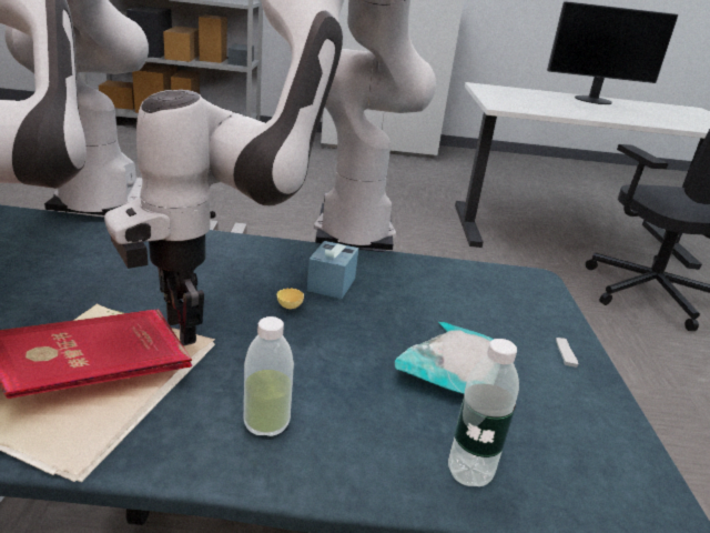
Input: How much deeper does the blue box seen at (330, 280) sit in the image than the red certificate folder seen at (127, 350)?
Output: Approx. 266 mm
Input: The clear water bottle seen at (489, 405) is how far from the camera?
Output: Approx. 655 mm
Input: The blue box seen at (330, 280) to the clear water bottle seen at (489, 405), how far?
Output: Approx. 482 mm
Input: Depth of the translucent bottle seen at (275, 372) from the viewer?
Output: Approx. 711 mm
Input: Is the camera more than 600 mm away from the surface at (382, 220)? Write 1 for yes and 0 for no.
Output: 1
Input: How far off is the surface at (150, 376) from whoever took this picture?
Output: Approx. 820 mm
